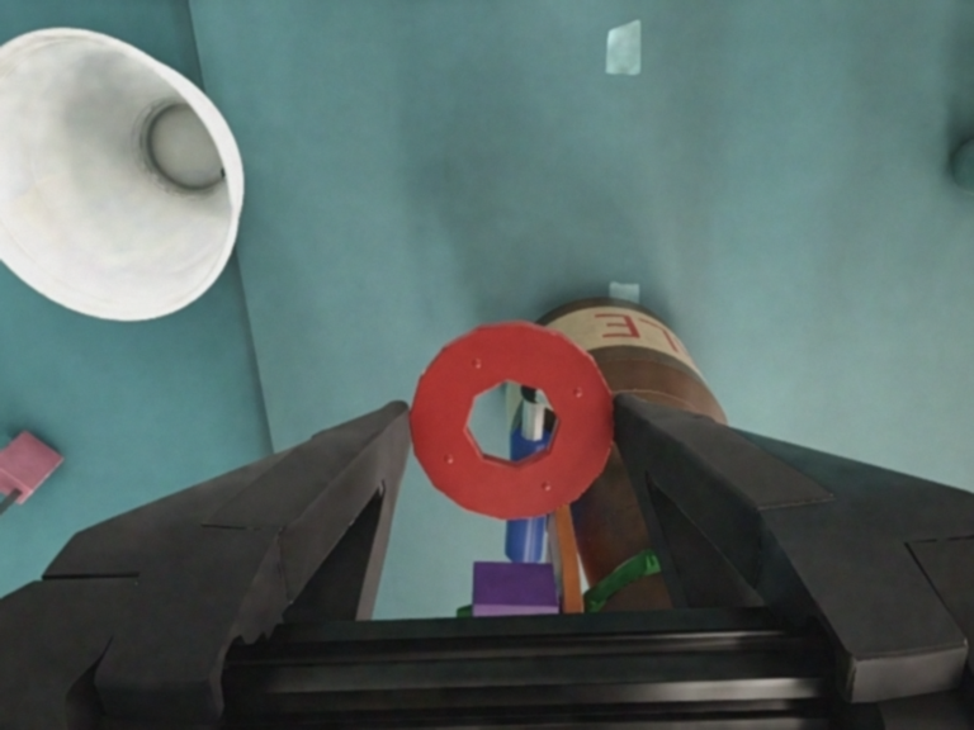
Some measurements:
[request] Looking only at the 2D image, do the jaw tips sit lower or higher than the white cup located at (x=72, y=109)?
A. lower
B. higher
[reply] A.
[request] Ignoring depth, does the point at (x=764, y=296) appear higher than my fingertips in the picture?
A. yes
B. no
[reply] A.
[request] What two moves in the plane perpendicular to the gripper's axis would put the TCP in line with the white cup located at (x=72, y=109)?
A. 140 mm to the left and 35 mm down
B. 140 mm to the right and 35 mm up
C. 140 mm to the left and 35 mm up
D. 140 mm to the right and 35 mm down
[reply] C.
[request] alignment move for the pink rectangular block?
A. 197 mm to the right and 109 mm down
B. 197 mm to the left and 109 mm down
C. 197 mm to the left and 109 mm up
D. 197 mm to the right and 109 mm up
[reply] B.
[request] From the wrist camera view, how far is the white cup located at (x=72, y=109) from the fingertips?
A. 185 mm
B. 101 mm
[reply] A.
